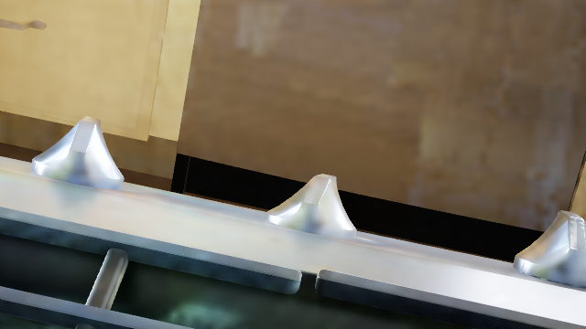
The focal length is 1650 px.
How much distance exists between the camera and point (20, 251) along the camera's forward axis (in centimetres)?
75.7

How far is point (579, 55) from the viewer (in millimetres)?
2351

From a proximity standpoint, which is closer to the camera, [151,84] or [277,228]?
[277,228]

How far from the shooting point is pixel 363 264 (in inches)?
30.53

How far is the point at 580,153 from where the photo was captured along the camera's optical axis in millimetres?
2424

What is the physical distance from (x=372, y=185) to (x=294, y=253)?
1715 millimetres

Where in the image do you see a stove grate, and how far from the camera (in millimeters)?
[38, 229], 734 millimeters

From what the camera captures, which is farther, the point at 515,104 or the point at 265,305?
the point at 515,104

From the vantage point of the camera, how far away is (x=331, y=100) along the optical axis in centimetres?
242.5

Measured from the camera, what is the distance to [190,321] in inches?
29.74

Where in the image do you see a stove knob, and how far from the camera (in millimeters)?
(81, 143), 814 millimeters

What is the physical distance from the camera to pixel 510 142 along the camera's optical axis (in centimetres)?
242.5

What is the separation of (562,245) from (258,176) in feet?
5.904

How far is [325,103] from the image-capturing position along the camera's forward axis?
242.9cm

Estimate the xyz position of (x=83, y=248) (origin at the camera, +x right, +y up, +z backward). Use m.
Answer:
(-0.094, -0.037, -0.736)

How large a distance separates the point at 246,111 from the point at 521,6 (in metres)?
0.436

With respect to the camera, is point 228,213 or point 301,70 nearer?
point 228,213

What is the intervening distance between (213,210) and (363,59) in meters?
1.590

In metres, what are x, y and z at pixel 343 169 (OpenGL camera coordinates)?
(0.076, -0.008, -2.476)
